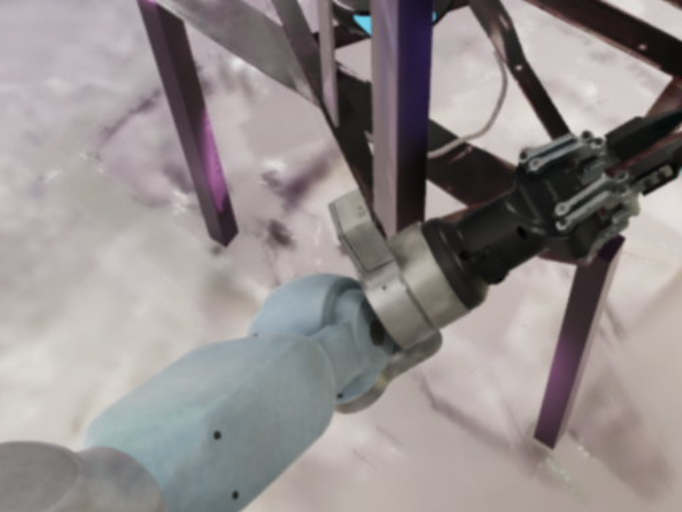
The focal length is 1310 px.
Q1. From where this photo was taken, how far away is point 383,10?
A1. I'd estimate 853 millimeters.

Q2. what is distance of point 35,444 to the camera
A2. It's roughly 669 millimeters from the lens.

Q3. Tell me which of point 516,221 and point 85,457 is more distant from the lens.
A3. It's point 516,221.

Q4. Need to know the nearer one: point 264,412 or point 525,67.
A4. Point 264,412 is the nearer one.

